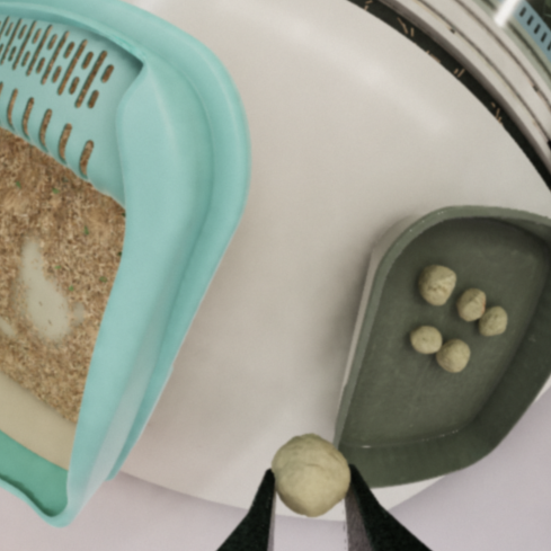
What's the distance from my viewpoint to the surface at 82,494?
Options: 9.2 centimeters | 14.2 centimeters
14.2 centimeters
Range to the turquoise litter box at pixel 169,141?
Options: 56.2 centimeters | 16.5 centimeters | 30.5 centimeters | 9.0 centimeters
9.0 centimeters
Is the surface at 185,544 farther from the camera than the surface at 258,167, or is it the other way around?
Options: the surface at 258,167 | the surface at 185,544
the surface at 185,544
